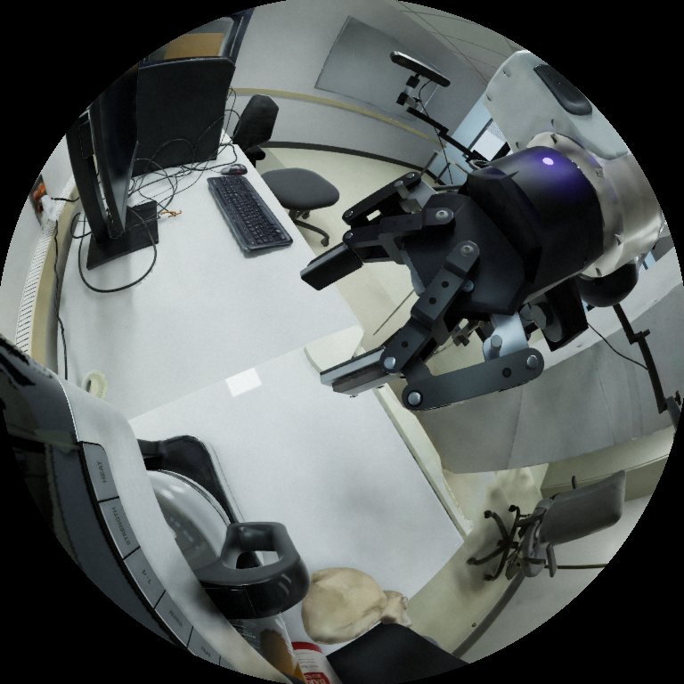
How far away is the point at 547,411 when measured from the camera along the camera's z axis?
705 mm

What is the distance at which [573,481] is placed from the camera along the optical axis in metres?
0.791

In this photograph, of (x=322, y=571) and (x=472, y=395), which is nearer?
(x=472, y=395)

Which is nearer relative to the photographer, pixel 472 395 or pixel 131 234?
pixel 472 395

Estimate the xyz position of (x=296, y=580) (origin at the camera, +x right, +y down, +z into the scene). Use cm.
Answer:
(-2.7, 13.8, 8.7)

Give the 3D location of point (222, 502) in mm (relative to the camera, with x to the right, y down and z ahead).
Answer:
(-131, 176, 197)

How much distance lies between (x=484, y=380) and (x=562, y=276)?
0.065 meters

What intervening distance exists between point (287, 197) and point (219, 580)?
56.92 inches

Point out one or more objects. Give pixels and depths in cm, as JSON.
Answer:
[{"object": "office chair", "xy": [543, 515], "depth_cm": 75.1}, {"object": "computer monitor", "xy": [133, 240], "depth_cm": 44.4}, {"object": "black keyboard", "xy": [232, 190], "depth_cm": 64.5}, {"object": "crumpled tan bag", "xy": [346, 601], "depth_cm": 16.8}, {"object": "black chair", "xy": [294, 192], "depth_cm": 117.4}]

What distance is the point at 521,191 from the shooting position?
2.46 inches

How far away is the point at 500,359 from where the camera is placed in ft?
0.251

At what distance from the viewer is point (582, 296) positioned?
150 mm

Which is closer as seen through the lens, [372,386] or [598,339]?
[372,386]

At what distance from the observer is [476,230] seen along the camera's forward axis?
95mm

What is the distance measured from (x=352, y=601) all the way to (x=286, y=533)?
0.176 metres

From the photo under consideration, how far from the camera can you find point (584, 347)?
53.7cm

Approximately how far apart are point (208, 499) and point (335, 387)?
0.603 ft

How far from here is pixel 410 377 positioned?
104mm
